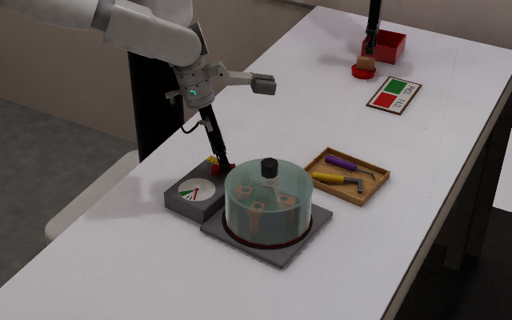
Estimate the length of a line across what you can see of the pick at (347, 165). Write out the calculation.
True span ≈ 11.0 cm
Edges: (325, 157), (374, 175)
Apparent span = √((374 - 325)² + (175 - 157)²) = 52 px
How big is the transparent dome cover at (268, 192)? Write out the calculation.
True span ≈ 16.3 cm
Edges: (268, 157), (268, 247)
Apparent span = 247 - 157 = 90 px
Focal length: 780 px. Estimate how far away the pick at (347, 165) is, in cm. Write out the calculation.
Depth = focal length × true span / apparent span = 780 × 11.0 / 52 = 165.0 cm
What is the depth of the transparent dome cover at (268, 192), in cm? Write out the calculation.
Depth = focal length × true span / apparent span = 780 × 16.3 / 90 = 141.3 cm
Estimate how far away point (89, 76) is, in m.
2.925
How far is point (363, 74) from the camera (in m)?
1.921
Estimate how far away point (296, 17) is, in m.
2.353
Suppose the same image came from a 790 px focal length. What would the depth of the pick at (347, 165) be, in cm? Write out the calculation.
Depth = focal length × true span / apparent span = 790 × 11.0 / 52 = 167.1 cm
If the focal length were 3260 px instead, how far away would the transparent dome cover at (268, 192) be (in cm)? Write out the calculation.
Depth = focal length × true span / apparent span = 3260 × 16.3 / 90 = 590.4 cm
